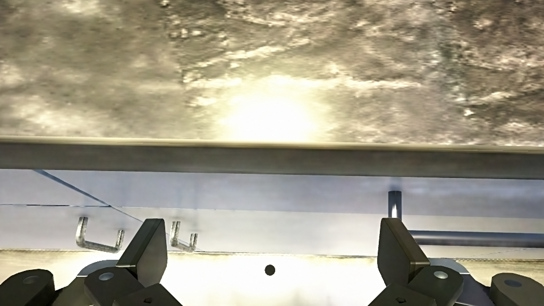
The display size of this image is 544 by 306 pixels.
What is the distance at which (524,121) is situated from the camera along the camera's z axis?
134mm

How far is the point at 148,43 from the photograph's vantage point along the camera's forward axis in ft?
0.46

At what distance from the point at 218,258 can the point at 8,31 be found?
0.86 m

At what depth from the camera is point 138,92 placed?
13.6 cm

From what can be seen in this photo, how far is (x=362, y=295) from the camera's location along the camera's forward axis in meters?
0.94

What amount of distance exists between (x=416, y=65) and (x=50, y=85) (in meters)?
0.12

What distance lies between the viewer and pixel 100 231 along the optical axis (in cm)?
51.7

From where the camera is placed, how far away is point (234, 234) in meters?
0.52

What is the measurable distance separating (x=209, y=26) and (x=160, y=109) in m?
0.03

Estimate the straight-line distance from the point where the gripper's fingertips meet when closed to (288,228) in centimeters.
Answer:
26.5

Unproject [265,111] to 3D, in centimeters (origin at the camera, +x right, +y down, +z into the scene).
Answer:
(-0.2, -1.3, 13.4)

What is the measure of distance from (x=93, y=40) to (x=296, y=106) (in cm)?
7.1

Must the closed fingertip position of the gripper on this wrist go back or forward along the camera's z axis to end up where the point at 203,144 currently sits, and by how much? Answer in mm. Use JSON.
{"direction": "back", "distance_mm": 49}

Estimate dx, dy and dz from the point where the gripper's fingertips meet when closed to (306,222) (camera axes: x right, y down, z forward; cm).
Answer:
(3.2, 3.3, 21.5)

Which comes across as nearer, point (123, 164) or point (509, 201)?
point (123, 164)

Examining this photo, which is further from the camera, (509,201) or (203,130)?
(509,201)

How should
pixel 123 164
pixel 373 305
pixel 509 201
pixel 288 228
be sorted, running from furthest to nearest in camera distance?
1. pixel 288 228
2. pixel 509 201
3. pixel 123 164
4. pixel 373 305

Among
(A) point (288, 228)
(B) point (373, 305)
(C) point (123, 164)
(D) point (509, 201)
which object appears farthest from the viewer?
(A) point (288, 228)

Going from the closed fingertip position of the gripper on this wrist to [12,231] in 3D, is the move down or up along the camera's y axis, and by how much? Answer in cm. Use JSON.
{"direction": "down", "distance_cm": 6.8}

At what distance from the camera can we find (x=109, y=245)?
71.8 centimetres

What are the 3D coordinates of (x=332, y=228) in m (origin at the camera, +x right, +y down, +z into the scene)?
(0.062, 0.076, 0.432)

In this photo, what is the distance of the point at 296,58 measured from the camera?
0.14 metres

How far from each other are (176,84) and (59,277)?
38.10 inches

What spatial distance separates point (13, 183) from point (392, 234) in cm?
22.8

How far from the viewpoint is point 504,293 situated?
4.40 inches

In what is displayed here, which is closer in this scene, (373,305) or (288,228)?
(373,305)

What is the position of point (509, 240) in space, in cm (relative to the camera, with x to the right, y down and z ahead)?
(13.8, 5.1, 24.6)
